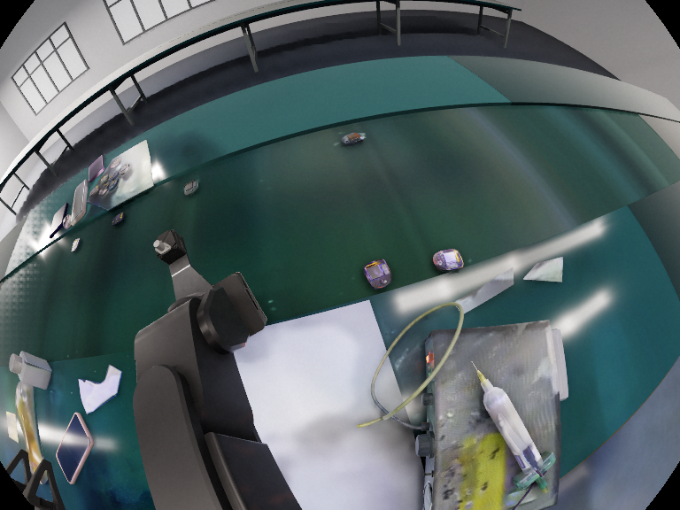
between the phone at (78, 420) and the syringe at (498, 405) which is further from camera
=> The phone.
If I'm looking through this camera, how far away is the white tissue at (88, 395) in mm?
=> Around 301 mm.
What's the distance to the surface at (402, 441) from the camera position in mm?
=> Around 261 mm.
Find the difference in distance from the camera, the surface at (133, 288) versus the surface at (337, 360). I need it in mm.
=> Around 96 mm.
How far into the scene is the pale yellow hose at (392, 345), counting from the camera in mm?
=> Around 313 mm.
